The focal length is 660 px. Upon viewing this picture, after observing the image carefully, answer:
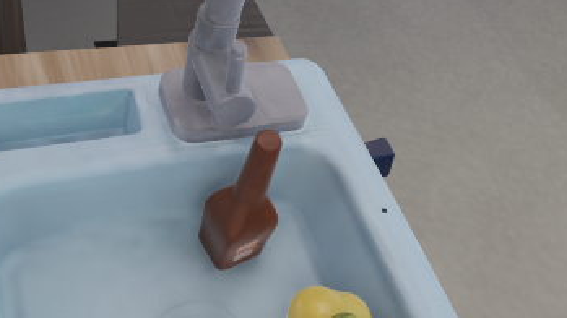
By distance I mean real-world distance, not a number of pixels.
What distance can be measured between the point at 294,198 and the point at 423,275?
0.341 feet

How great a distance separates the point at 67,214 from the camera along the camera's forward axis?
1.224 ft

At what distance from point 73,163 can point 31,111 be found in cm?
5.3

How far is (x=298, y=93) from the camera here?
1.375 ft

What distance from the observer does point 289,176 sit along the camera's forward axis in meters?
0.427

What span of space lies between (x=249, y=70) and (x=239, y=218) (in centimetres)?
10.5

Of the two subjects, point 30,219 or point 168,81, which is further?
point 168,81

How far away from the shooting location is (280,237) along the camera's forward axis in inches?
16.87

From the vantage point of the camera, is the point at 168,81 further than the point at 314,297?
Yes

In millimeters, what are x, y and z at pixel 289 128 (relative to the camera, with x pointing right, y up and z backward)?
(4, 19, -408)

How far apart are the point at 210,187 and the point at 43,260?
104 millimetres

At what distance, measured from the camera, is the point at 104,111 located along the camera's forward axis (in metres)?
0.408

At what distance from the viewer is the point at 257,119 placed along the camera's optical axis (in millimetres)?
396

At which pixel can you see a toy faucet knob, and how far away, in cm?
(229, 107), 34.9 cm

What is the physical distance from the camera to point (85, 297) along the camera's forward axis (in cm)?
37.2

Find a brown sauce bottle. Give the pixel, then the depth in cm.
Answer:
(233,240), 37.1 cm

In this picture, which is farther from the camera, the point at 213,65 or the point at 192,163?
the point at 192,163

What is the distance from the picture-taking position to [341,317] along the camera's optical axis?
0.331 metres

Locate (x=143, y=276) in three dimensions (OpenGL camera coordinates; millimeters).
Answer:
(-81, -68, -389)
